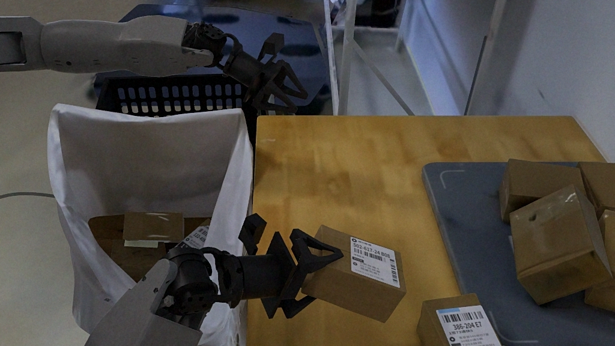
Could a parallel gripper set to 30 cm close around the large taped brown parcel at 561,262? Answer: Yes
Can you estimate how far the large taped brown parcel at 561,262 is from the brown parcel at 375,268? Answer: 33.2 cm
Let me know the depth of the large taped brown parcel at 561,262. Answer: 87.1 cm
